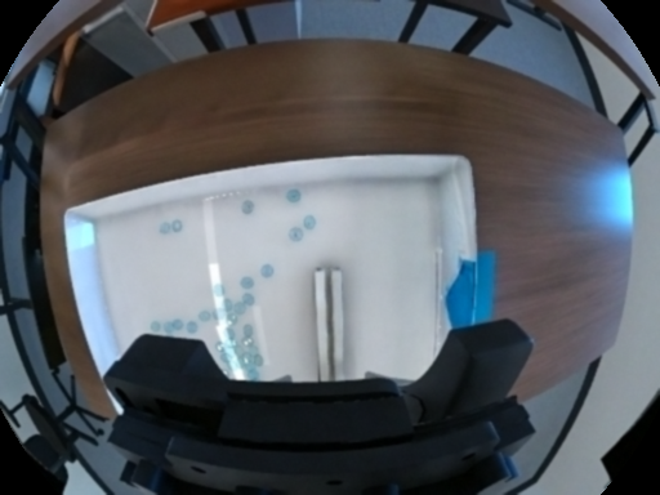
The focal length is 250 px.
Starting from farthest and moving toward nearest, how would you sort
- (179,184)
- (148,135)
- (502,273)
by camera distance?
(502,273), (148,135), (179,184)

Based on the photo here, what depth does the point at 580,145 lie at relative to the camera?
207 millimetres

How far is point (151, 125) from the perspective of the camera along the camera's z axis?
185 millimetres

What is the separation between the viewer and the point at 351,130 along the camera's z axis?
196mm

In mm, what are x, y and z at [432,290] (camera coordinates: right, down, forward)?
(91, 39, 211)

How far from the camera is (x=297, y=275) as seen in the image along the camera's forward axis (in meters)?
0.204

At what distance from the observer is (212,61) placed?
0.596 feet

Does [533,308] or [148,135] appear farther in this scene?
[533,308]

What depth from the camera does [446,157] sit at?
169 mm

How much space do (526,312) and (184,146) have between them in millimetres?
397

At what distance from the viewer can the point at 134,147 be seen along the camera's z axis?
0.186 metres

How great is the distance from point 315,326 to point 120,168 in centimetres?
25.2

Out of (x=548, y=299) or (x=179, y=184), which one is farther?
(x=548, y=299)

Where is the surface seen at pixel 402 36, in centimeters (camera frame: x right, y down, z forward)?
(27.3, -79.1, 68.9)

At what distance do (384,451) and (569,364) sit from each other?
0.461 meters

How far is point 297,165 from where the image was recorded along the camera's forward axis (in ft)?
0.547

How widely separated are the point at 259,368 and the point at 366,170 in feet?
0.644

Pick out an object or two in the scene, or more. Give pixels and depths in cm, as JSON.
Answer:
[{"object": "silver metal bar", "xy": [330, 282], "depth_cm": 19.0}]
